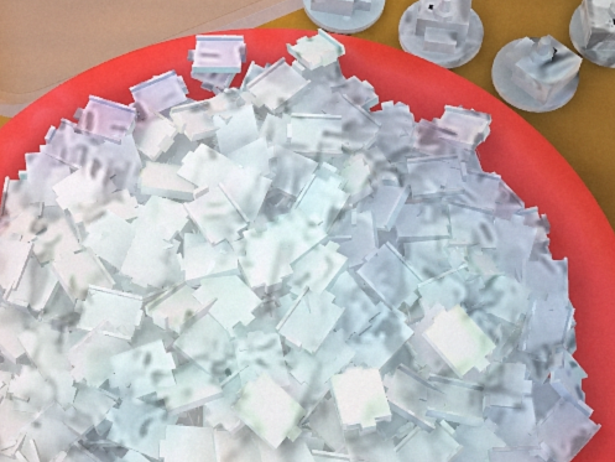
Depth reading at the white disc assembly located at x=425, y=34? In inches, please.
Roughly 17.2 inches
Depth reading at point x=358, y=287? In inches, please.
Roughly 14.1 inches
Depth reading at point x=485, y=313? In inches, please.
Roughly 14.4 inches
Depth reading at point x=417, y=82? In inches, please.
Roughly 16.2 inches
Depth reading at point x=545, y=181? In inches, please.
Roughly 15.5 inches
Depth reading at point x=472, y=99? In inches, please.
Roughly 16.1 inches
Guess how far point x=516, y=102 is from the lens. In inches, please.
Roughly 16.9 inches
